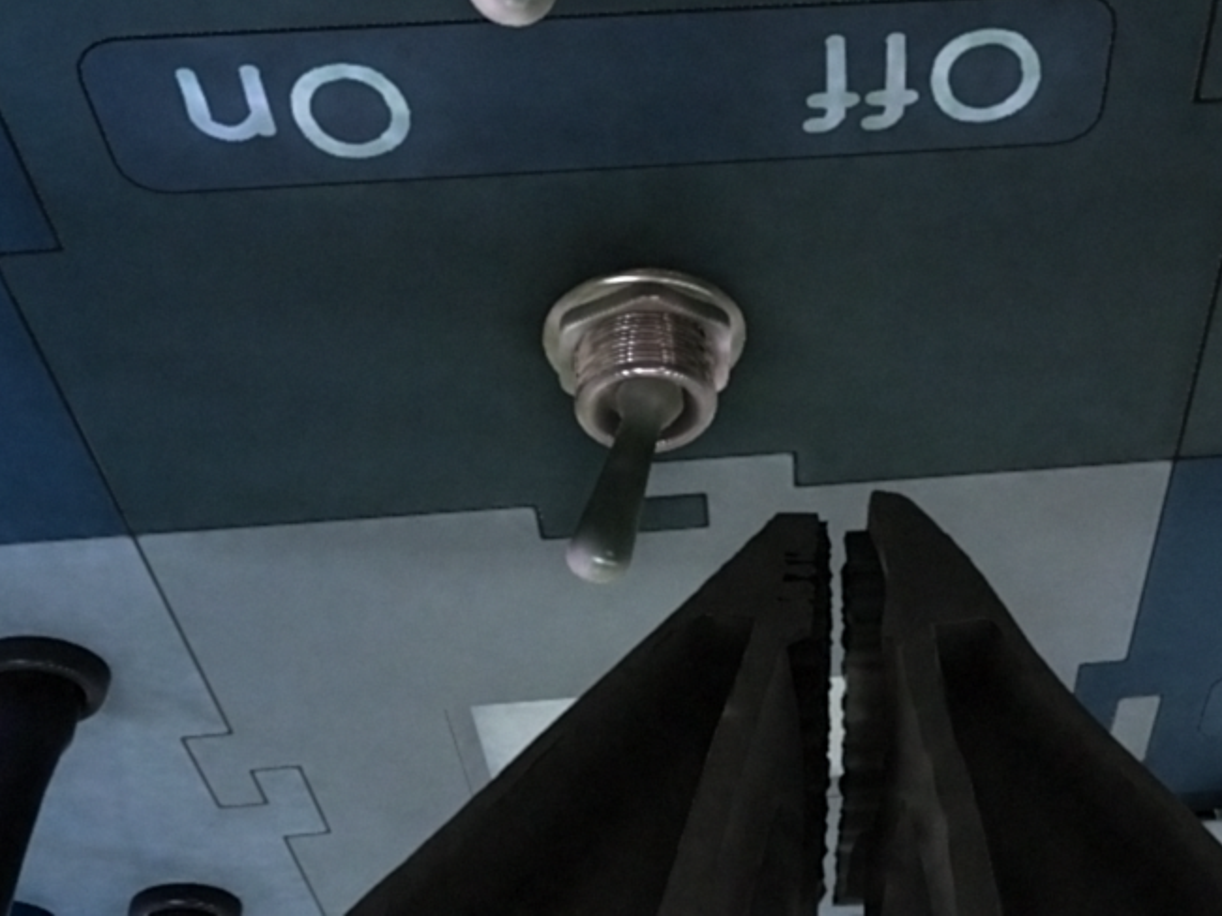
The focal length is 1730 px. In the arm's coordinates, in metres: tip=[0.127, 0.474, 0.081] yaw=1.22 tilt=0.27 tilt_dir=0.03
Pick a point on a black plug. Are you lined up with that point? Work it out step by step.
Black plug: at (2, 800)
Going straight down, the gripper lands at: (809, 333)
Offset right in the image: about -0.080 m
Offset up in the image: about -0.040 m
Image right, in the arm's axes = (cos(yaw), sin(yaw)) = (cos(1.22), sin(1.22)) = (0.344, 0.939)
Image up, in the arm's axes = (-sin(yaw), cos(yaw)) = (-0.939, 0.344)
Move = offset right * image right + offset up * image up = -0.080 * (0.344, 0.939) + (-0.040) * (-0.939, 0.344) = (0.010, -0.089) m
Target = tip + move = (0.127, 0.474) + (0.010, -0.089) = (0.137, 0.385) m
Distance to move = sqrt(0.010^2 + (-0.089)^2) = 0.090 m
Lined up (within 0.02 m)? 0.090 >= 0.02, so no
